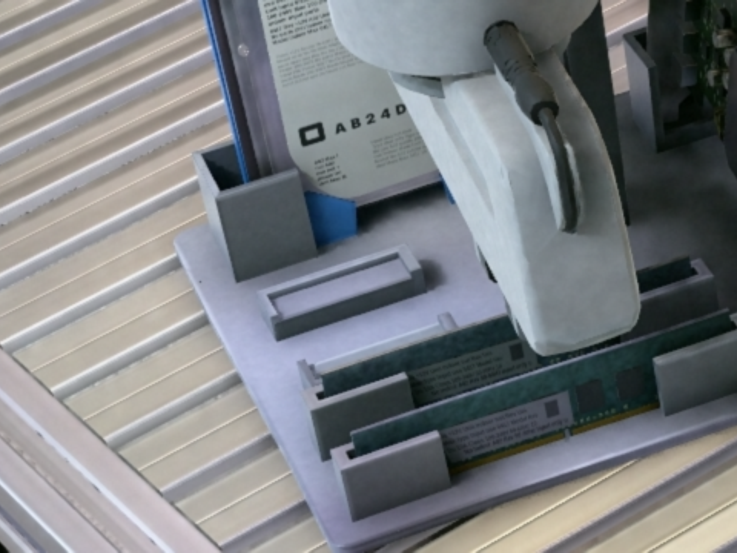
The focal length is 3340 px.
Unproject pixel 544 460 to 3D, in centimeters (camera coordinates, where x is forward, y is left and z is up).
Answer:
(111.5, -5.9, -6.1)

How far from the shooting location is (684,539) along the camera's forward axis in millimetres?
1077

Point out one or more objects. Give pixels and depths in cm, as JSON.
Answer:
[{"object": "ram stick", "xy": [542, 409], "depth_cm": 111.2}]

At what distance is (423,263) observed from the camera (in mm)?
1222

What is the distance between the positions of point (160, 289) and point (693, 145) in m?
0.21

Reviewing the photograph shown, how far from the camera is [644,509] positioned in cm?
110.3

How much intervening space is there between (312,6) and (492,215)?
0.586 feet

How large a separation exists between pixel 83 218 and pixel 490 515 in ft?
0.86

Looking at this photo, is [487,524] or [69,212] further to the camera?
[69,212]

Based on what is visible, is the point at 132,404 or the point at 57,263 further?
the point at 57,263

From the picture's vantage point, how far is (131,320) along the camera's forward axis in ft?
4.05

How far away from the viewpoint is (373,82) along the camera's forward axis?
3.974 ft

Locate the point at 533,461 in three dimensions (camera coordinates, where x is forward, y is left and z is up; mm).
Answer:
(1116, -55, -62)

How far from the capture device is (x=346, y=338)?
1.19 meters

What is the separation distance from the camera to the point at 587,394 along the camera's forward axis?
1.11 metres

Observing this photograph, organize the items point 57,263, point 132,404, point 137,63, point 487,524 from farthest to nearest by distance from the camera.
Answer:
1. point 137,63
2. point 57,263
3. point 132,404
4. point 487,524

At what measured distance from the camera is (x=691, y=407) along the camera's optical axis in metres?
1.12

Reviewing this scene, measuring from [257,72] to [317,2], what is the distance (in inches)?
1.33
